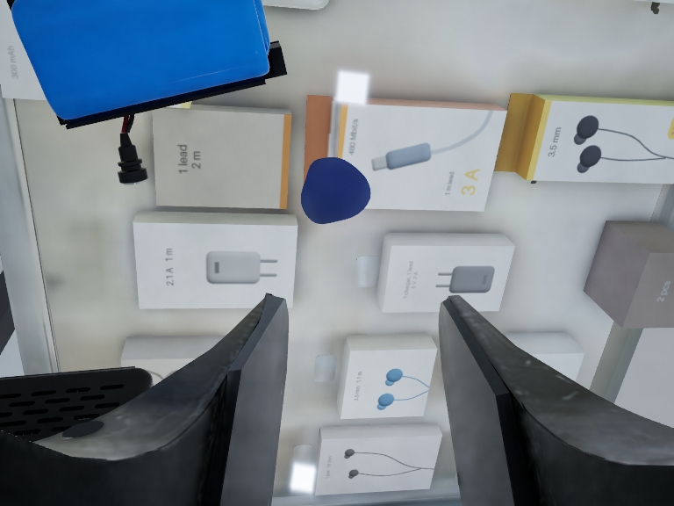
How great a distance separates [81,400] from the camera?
0.766ft

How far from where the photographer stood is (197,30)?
0.172m

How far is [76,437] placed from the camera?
0.073 meters

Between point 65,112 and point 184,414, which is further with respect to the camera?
point 65,112

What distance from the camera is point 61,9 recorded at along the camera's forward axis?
0.541 ft

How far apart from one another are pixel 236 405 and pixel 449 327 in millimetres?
57

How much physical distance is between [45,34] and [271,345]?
0.380 ft

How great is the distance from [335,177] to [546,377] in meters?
0.144

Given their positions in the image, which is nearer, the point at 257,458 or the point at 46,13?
the point at 257,458

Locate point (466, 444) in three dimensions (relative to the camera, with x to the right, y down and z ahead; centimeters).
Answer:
(2.6, 3.9, 11.8)

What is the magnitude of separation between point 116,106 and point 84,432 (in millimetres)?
133

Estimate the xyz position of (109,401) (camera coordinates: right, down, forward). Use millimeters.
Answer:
(-91, 59, 231)

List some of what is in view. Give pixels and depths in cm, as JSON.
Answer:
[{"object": "blue pry pick", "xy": [329, 197], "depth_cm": 22.7}]

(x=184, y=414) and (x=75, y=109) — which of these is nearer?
(x=184, y=414)

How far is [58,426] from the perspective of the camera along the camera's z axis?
8.62 inches

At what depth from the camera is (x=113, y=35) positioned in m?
0.170

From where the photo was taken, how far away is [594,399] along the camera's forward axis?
8.4 cm

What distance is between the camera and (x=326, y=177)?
0.223 metres
